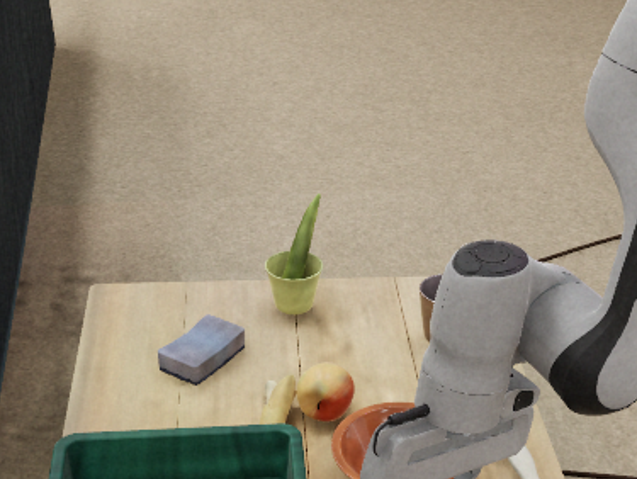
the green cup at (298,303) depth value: 5.3ft
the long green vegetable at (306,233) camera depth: 5.4ft
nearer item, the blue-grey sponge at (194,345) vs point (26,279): the blue-grey sponge at (194,345)
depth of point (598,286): 8.4ft
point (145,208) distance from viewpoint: 9.4ft
